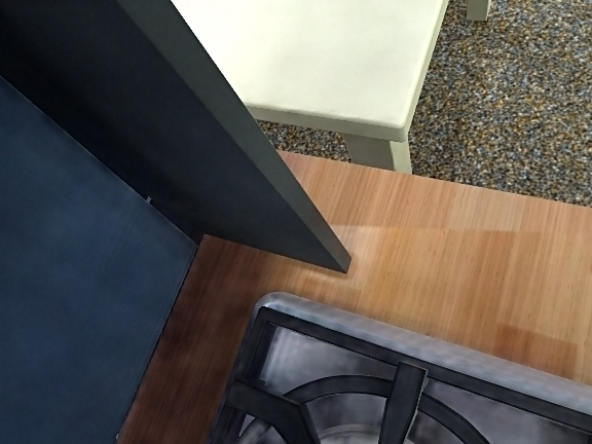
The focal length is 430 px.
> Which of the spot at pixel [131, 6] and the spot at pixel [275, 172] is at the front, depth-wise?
the spot at pixel [131, 6]
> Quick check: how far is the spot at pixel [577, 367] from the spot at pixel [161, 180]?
approximately 0.170 metres
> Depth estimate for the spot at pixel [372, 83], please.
approximately 0.278 metres
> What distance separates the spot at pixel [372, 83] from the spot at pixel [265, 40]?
approximately 0.094 metres
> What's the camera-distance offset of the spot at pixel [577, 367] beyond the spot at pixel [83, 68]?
approximately 0.073 metres
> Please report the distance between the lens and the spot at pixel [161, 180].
approximately 0.153 metres
